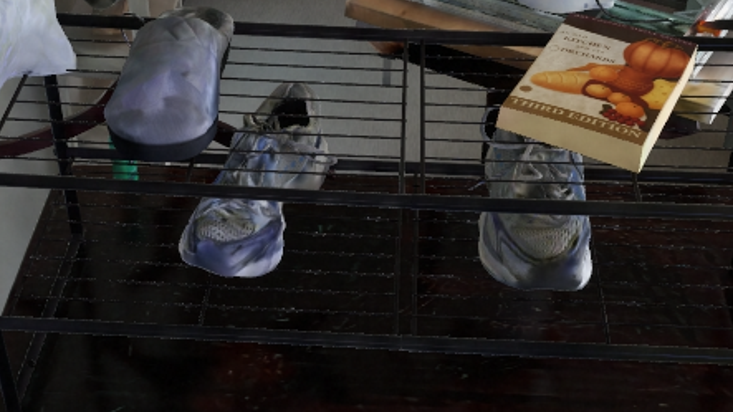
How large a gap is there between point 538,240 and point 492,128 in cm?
79.4

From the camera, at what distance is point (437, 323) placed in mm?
1380

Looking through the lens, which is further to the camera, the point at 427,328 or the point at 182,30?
the point at 427,328

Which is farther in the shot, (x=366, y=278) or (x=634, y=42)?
(x=366, y=278)

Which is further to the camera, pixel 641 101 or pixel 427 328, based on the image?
pixel 427 328

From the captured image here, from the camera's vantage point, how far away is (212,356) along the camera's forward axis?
132.9cm

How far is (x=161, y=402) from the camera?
127.3 cm

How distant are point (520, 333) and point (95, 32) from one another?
123.0 cm

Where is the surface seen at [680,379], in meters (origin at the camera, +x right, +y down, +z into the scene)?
(0.340, 0.188, 1.320)

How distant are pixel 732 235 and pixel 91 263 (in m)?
0.790

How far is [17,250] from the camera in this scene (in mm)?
2185

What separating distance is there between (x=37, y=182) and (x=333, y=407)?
41.1 centimetres

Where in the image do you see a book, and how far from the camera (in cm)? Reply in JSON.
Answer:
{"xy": [611, 93], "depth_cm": 112.6}

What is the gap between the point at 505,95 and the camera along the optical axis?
1.910 metres

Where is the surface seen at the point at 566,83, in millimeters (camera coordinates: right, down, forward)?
(188, -115, 1138)

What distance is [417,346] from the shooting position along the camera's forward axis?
1.148 m

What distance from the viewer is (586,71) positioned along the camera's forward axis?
1.156 m

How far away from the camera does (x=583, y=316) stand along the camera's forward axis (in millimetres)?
1395
